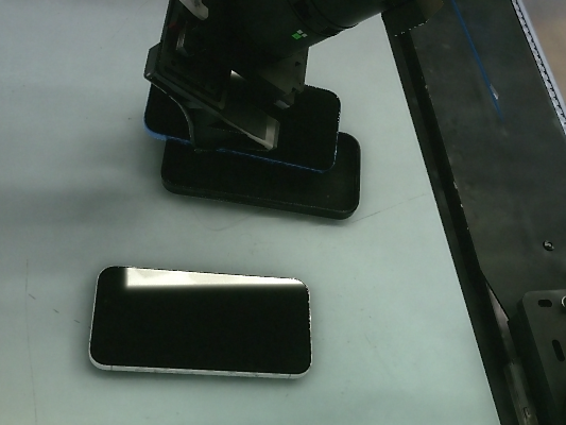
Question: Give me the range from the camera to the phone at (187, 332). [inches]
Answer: 19.0

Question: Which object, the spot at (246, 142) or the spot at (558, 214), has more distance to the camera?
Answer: spot at (558, 214)

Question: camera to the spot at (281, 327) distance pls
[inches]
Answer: 19.6

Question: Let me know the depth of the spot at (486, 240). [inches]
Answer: 22.6

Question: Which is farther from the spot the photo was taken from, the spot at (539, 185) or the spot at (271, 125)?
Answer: spot at (539, 185)

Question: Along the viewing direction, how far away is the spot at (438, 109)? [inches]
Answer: 25.0

